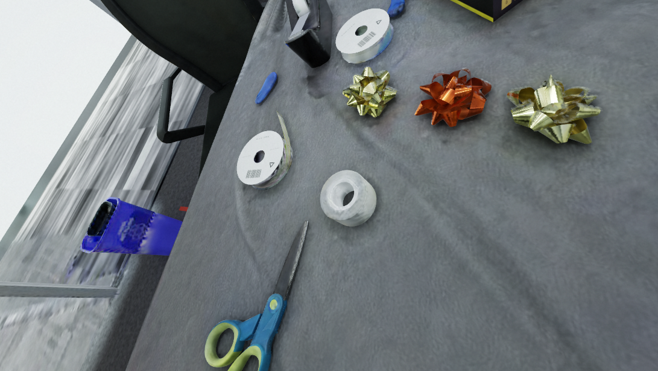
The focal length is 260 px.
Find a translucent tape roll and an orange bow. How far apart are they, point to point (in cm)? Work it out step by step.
Translucent tape roll: pixel (347, 179), depth ≈ 27.2 cm
Orange bow: pixel (466, 93), depth ≈ 25.0 cm
Gap across the image ≈ 13.9 cm
Depth gap = 27.2 - 25.0 = 2.2 cm
Total distance = √(gap across the image² + depth gap²) = √(13.9² + 2.2²) = 14.1 cm
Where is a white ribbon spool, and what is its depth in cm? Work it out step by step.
Pixel: (270, 149)
Opposite edges: (244, 183), (288, 135)
Size in pixels = √((288 - 244)² + (183 - 135)²) = 65 px
Actual size ≈ 8.7 cm
Depth = focal length · actual size / size in pixels = 260 · 8.7 / 65 = 34.8 cm
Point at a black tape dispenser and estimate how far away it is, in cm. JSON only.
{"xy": [311, 32], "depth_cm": 36.2}
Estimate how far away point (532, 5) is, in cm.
28.6
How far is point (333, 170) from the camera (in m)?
0.322
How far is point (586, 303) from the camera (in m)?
0.175
